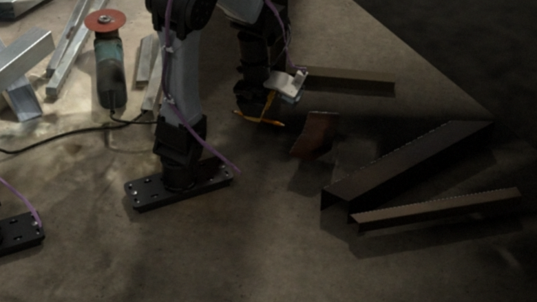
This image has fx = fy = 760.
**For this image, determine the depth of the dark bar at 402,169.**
1.41 meters, roughly.

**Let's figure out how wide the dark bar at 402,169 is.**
About 0.08 meters across.

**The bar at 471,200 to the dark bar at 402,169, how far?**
Looks like 0.14 meters.

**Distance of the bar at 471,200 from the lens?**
I'd estimate 1.37 meters.

